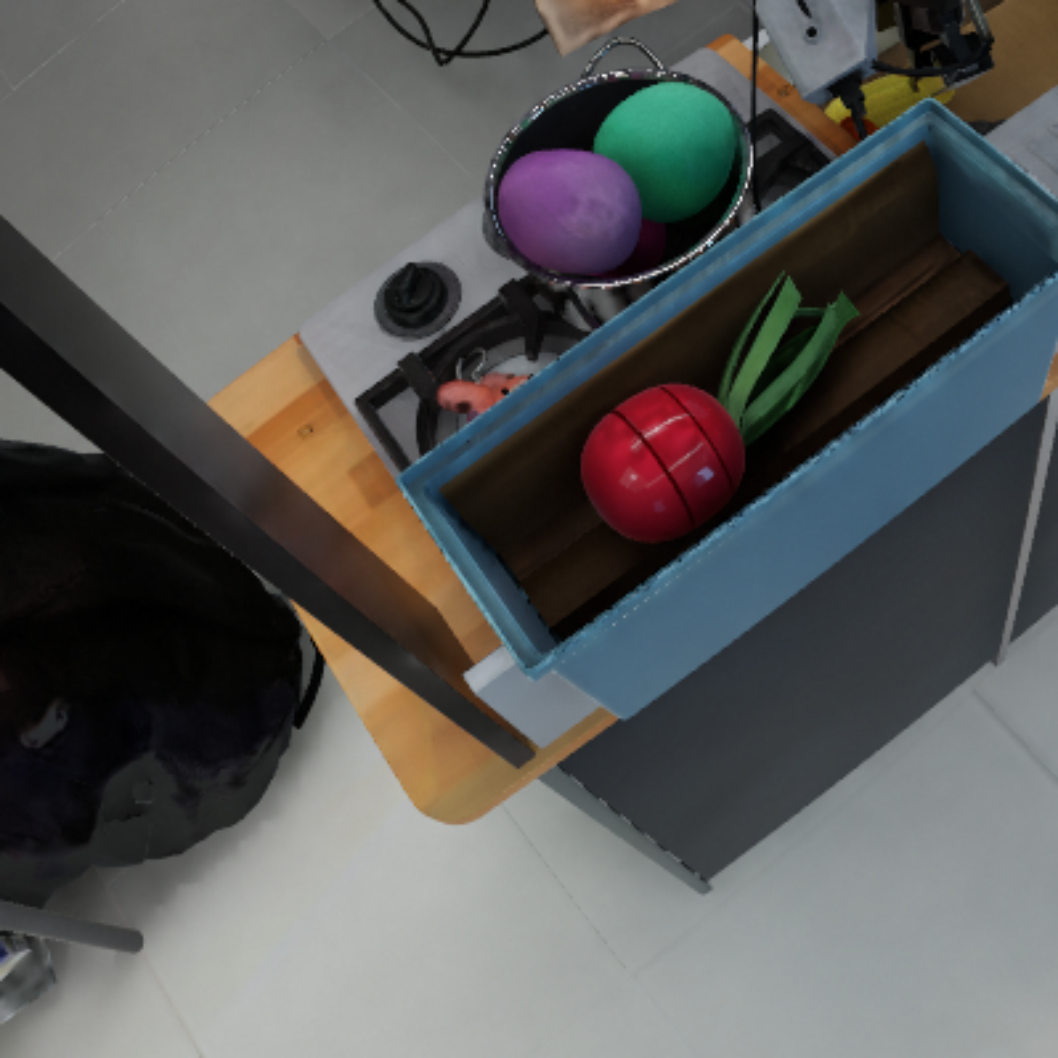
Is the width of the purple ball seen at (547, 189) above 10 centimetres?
no

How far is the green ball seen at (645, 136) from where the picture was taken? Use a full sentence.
Relative to the camera, the green ball seen at (645, 136) sits at a depth of 57 centimetres.

